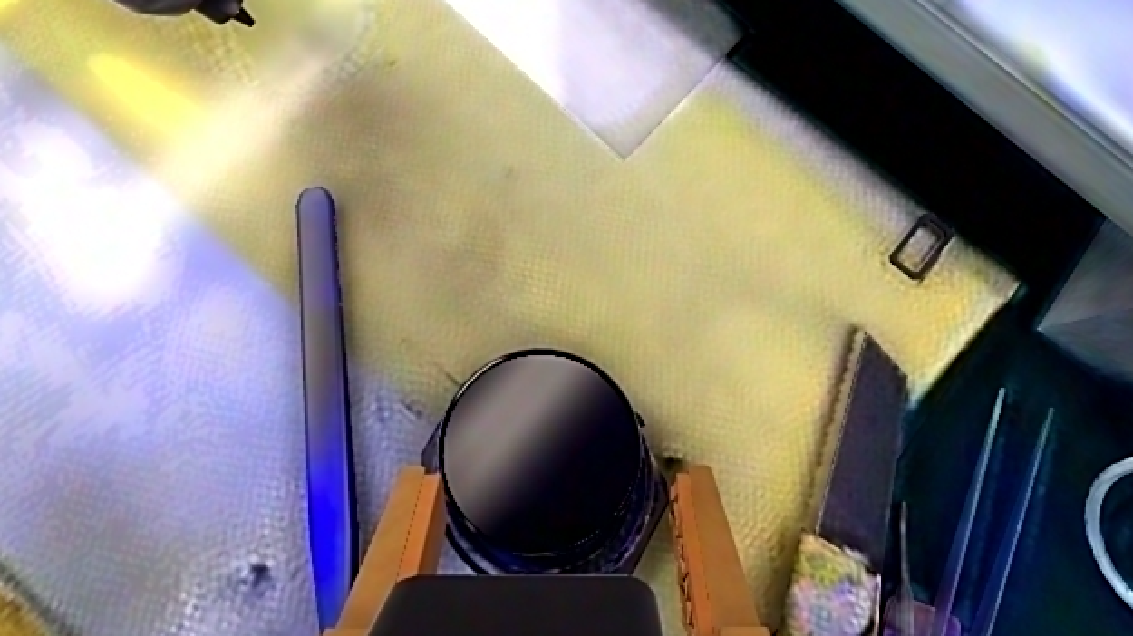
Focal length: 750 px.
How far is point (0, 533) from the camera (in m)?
0.174
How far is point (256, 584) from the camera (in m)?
0.172
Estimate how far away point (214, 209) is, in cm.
19.0
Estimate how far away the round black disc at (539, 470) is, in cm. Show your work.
Real size ~ 4.4 cm
Opposite edges: (539, 348), (539, 555)
Apparent size = 555 - 348 = 207 px
Depth = focal length * real size / apparent size = 750 * 4.4 / 207 = 15.9 cm
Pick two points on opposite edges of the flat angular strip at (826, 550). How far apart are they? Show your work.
Real size ~ 2.2 cm
Opposite edges: (795, 547), (884, 557)
Apparent size = sqrt((884 - 795)**2 + (557 - 547)**2) = 90 px
